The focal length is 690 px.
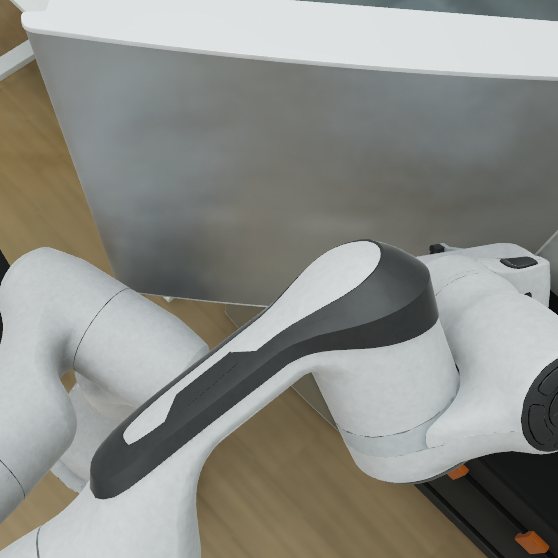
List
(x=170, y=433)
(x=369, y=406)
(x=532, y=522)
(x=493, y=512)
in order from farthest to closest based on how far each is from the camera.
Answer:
(x=493, y=512) > (x=532, y=522) > (x=369, y=406) > (x=170, y=433)

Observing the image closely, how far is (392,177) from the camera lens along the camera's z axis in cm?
66.5

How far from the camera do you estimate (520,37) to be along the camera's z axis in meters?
0.547

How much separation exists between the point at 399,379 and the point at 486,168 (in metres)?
0.293

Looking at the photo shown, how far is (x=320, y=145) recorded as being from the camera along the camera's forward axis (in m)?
0.621

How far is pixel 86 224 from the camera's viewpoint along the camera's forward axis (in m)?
2.158

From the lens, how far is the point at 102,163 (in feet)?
2.218

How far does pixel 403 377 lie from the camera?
440mm

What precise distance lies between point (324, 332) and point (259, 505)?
1.558 metres

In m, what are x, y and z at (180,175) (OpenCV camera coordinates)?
(-0.097, -0.102, 0.682)

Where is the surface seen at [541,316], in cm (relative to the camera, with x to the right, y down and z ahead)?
(17.7, 2.5, 46.8)

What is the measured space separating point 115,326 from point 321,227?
0.246 meters

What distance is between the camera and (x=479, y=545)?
72.29 inches

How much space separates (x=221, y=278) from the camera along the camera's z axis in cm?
90.4

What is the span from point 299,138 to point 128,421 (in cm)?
29.4

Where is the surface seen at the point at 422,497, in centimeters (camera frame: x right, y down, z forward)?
(40.1, 61.0, 191.8)

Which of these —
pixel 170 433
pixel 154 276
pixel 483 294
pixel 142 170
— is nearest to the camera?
pixel 170 433

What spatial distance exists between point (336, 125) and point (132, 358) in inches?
12.42

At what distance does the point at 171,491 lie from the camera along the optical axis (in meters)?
0.423

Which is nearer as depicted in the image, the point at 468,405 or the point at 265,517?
the point at 468,405

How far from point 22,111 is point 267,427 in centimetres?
132.7

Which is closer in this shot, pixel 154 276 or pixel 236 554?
pixel 154 276

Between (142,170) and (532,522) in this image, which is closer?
(142,170)
